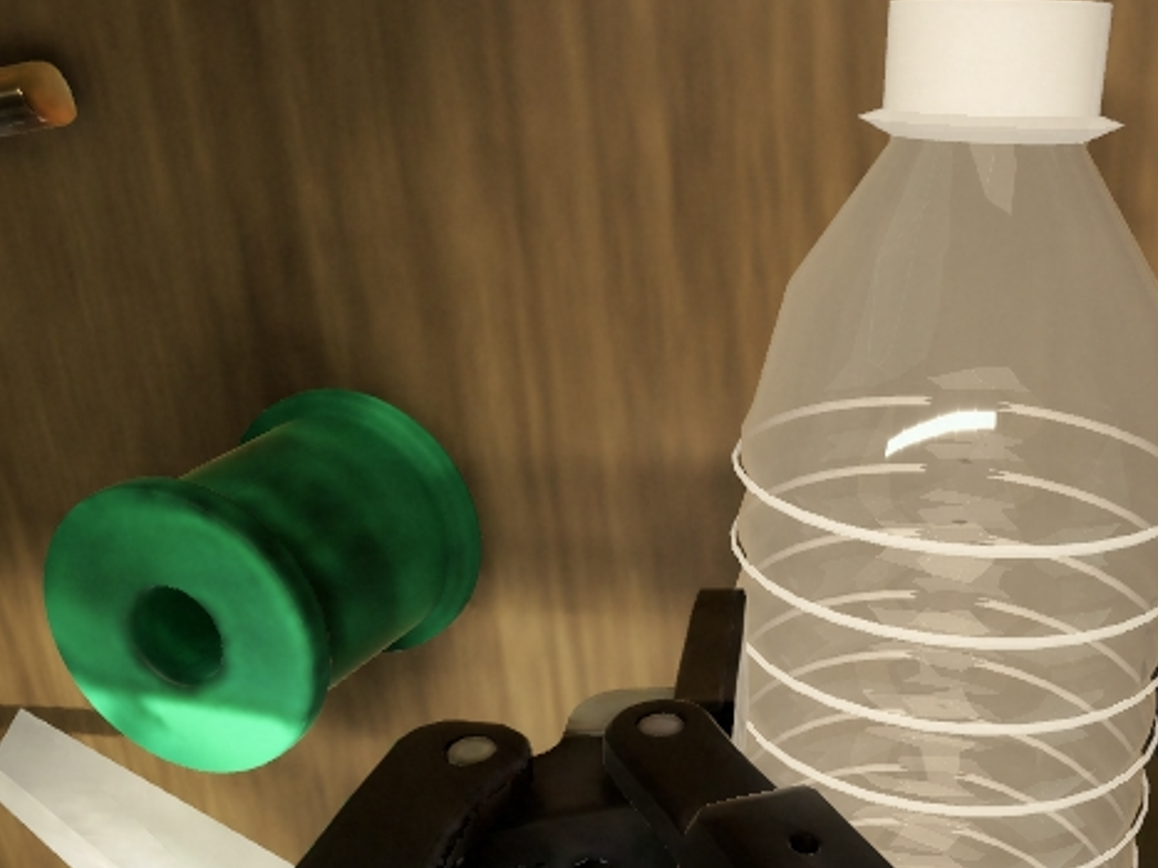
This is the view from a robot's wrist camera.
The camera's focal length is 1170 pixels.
Q1. longest dimension the green spool
A) 1.7 inches
B) 2.8 inches
A1. B

Q2. Who's farther from the camera here, the clear plastic water bottle or the green spool?
A) the green spool
B) the clear plastic water bottle
A2. A

Q3. Now find how far the green spool located at (239, 651) is from the clear plastic water bottle located at (1017, 306).
A) 1.4 inches
B) 2.7 inches
C) 5.2 inches
D) 0.7 inches
A3. C

Q4. the green spool, width
A) 3.0 inches
B) 1.7 inches
C) 1.0 inches
D) 0.6 inches
A4. B

